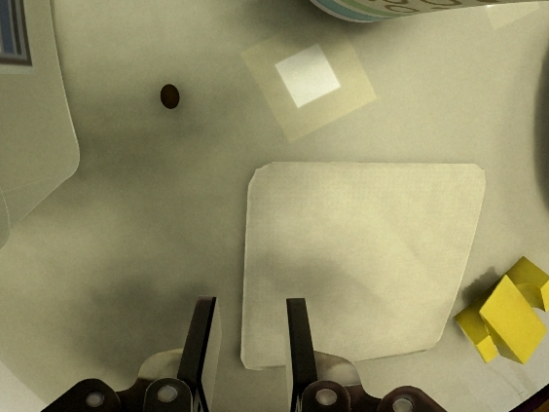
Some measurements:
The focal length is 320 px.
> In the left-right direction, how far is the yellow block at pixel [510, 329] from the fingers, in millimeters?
Right 150 mm
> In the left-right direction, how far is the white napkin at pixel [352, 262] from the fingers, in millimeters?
Right 49 mm
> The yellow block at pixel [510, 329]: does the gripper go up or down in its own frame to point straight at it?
Down
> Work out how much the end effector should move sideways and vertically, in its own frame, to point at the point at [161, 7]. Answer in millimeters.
Left 40 mm; up 114 mm
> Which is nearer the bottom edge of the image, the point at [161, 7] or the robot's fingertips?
The robot's fingertips
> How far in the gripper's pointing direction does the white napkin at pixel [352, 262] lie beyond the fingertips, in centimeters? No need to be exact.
Approx. 4 cm
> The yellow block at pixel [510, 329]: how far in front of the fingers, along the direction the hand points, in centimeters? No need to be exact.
Approx. 1 cm
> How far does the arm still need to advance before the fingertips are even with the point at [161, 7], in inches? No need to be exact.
Approx. 2 in
